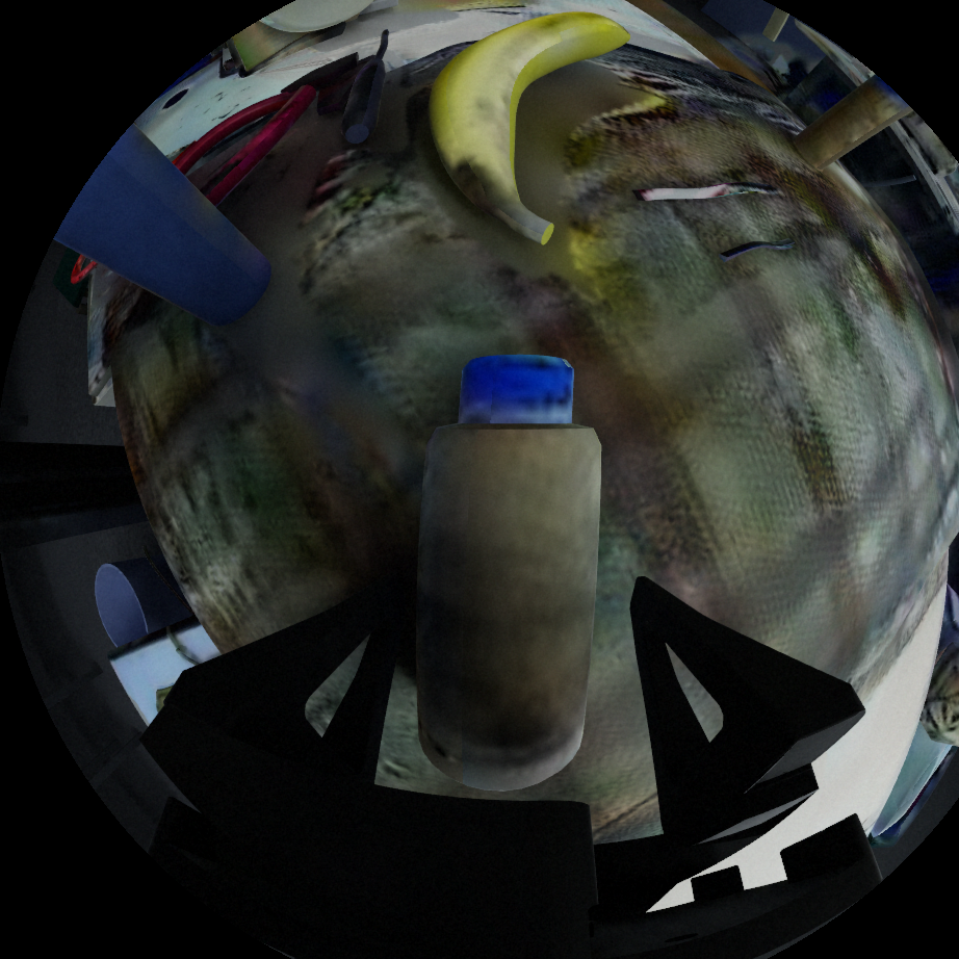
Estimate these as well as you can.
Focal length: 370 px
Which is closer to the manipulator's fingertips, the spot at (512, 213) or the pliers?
spot at (512, 213)
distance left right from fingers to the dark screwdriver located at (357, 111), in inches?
left 2.8
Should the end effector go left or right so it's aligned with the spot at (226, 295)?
left
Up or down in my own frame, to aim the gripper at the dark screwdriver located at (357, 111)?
up
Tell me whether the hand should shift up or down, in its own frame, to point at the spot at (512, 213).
up
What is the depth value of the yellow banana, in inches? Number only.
3.2
